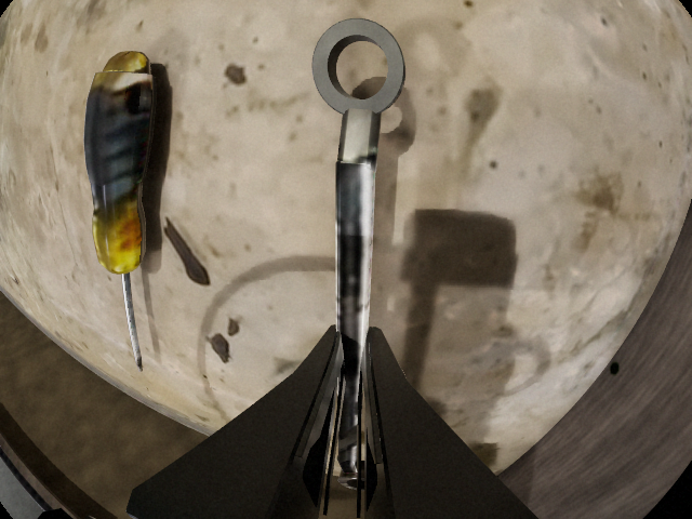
Comparing how far the spot at pixel (71, 436) and the ring spanner near (349, 294) are from the camera, the nearer is the ring spanner near (349, 294).
The estimated depth of the screwdriver near (131, 108) from the camera is 0.086 metres.
Seen from the camera, the spot at pixel (345, 234) lies at a depth of 0.078 metres.
Along the camera's viewing axis, the spot at pixel (188, 496) is 0.026 metres out.
